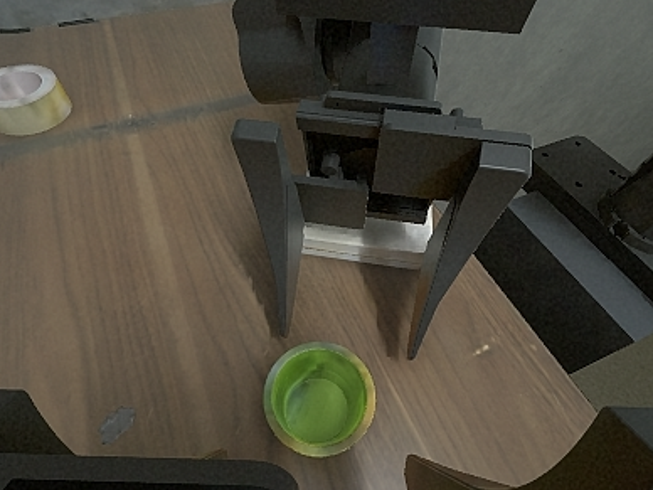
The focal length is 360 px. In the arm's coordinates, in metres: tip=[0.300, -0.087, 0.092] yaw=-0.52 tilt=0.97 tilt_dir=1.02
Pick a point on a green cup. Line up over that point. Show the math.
Green cup: pixel (307, 404)
Spot straight below the gripper: (313, 471)
Offset right in the image ≈ -0.005 m
Offset up in the image ≈ 0.033 m
Image right, in the arm's axes = (cos(yaw), sin(yaw)) = (cos(-0.52), sin(-0.52)) = (0.868, -0.497)
Image up, in the arm's axes = (-sin(yaw), cos(yaw)) = (0.497, 0.868)
Move = offset right × image right + offset up × image up = -0.005 × (0.868, -0.497) + 0.033 × (0.497, 0.868) = (0.012, 0.031) m
New position = tip + move = (0.300, -0.087) + (0.012, 0.031) = (0.312, -0.056) m
Distance to move = √(0.012² + 0.031²) = 0.033 m
Lined up already (within 0.02 m)? 0.033 ≥ 0.02, so no
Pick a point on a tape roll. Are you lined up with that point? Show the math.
Tape roll: pixel (37, 95)
Spot straight below the gripper: (313, 471)
Offset right in the image ≈ -0.254 m
Offset up in the image ≈ 0.284 m
Image right, in the arm's axes = (cos(yaw), sin(yaw)) = (cos(-0.52), sin(-0.52)) = (0.868, -0.497)
Image up, in the arm's axes = (-sin(yaw), cos(yaw)) = (0.497, 0.868)
Move = offset right × image right + offset up × image up = -0.254 × (0.868, -0.497) + 0.284 × (0.497, 0.868) = (-0.079, 0.373) m
New position = tip + move = (0.300, -0.087) + (-0.079, 0.373) = (0.221, 0.286) m
Distance to move = √((-0.079)² + 0.373²) = 0.381 m
Lined up (within 0.02 m)? 0.381 ≥ 0.02, so no
